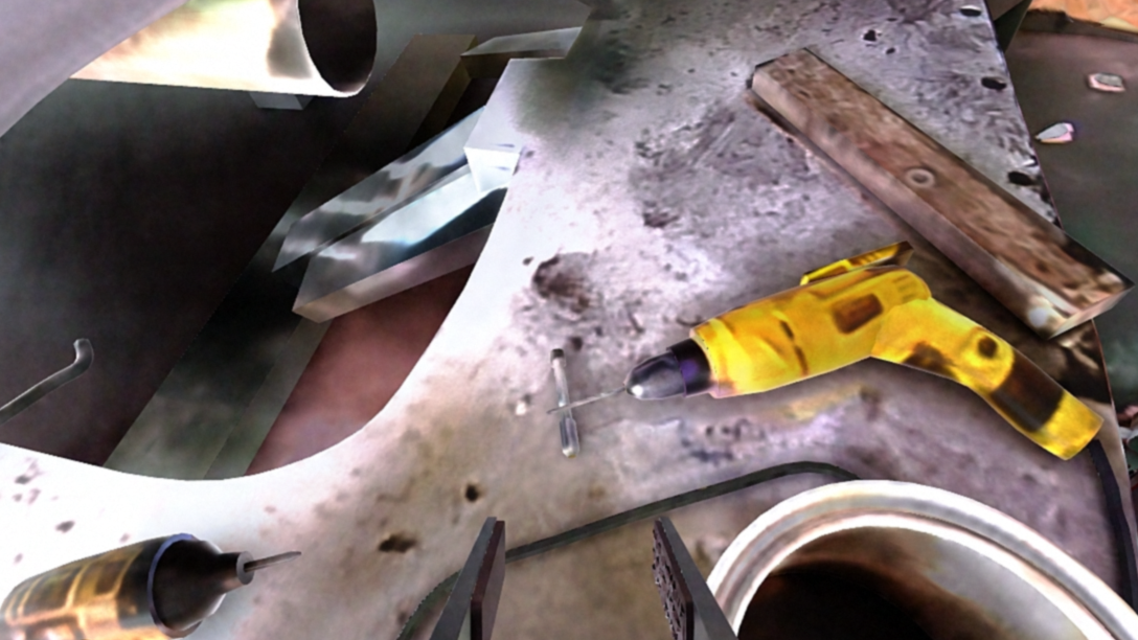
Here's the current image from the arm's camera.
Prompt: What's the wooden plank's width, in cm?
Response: 7.4 cm.

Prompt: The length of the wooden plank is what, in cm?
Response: 37.0 cm.

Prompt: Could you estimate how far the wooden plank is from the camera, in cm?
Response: 45.1 cm.

